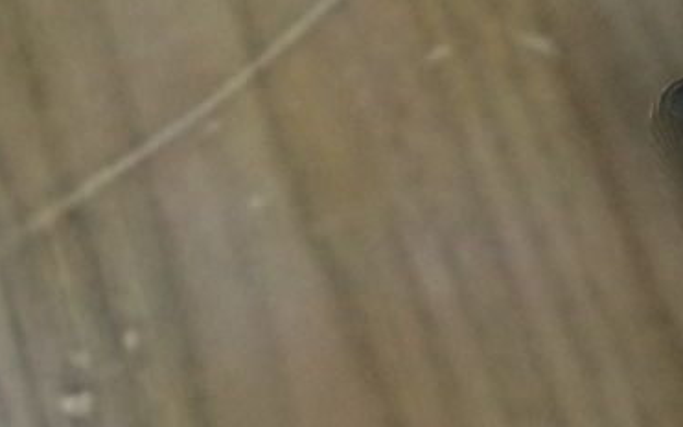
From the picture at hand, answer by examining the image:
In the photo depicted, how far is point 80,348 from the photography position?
44.5 cm

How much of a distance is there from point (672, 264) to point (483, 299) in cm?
2.2

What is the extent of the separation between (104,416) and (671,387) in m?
0.07

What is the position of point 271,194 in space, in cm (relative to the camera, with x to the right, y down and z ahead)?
(-0.8, -0.2, 45.6)

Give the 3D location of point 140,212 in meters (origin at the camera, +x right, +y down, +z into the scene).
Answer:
(-0.024, 0.000, 0.456)

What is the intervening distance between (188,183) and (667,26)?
0.201 feet

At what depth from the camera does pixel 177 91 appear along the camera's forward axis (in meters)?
0.47

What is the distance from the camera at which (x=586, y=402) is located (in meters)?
0.43

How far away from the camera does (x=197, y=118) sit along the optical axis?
0.46 m

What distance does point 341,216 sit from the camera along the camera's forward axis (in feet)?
1.49

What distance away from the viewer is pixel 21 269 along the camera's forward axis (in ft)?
1.48

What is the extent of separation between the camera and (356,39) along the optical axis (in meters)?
0.47

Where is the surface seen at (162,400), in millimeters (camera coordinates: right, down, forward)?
(-20, 21, 439)

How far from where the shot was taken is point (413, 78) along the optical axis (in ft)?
1.52

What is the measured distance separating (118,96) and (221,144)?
1.5 cm

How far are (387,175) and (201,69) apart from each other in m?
0.03

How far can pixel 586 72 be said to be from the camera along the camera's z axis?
18.21 inches
